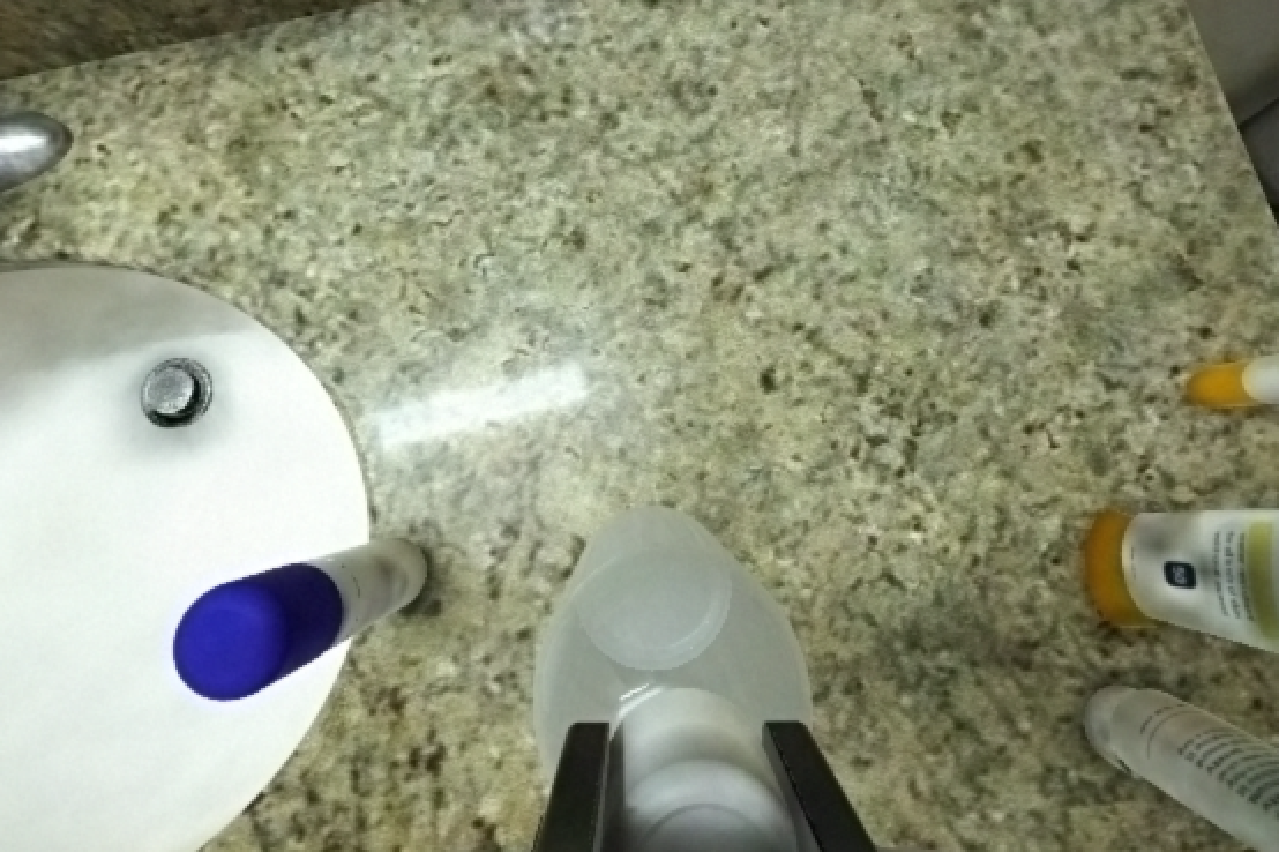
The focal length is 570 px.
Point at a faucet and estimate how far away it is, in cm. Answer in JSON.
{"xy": [12, 155], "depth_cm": 31.0}
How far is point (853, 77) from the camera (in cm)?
33.0
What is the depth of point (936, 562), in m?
0.29
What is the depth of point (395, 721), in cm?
28.0
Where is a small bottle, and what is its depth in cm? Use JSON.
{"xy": [368, 585], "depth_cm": 22.9}
